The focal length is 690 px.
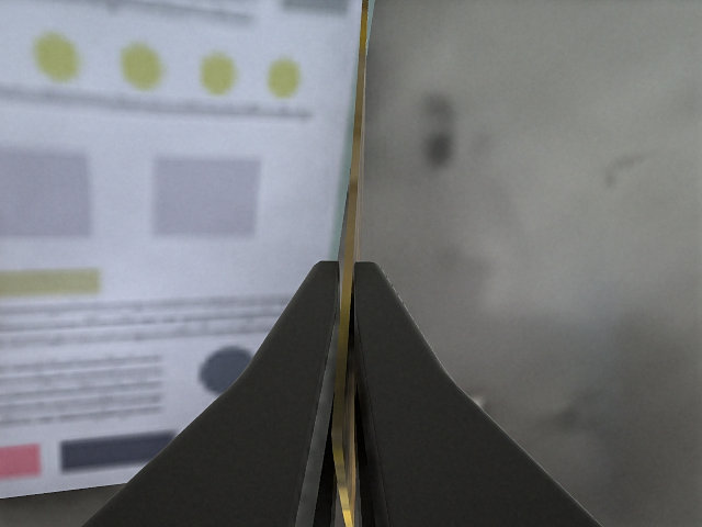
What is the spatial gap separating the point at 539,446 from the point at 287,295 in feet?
0.34

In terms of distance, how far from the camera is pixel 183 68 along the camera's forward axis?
5.39 inches

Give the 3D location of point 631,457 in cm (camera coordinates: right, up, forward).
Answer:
(9.6, -6.6, 23.6)

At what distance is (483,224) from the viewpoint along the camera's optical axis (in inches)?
6.99

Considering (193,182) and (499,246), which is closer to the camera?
(193,182)

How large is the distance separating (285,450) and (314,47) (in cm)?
10.9

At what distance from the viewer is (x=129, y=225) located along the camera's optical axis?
0.15 metres

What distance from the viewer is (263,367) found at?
6.3 cm

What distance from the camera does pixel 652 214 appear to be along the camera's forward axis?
7.58 inches

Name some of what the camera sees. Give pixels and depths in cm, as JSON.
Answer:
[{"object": "thin rectangular panel", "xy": [343, 356], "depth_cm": 7.7}]

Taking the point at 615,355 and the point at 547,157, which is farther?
the point at 615,355

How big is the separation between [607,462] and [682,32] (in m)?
0.14

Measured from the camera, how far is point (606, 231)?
190 millimetres

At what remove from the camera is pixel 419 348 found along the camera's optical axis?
0.219ft

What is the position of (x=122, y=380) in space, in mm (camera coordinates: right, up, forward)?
(-54, -28, 163)

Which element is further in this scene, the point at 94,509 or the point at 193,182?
the point at 94,509

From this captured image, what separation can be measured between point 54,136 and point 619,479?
0.683 ft

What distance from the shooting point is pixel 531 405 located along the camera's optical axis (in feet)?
0.69
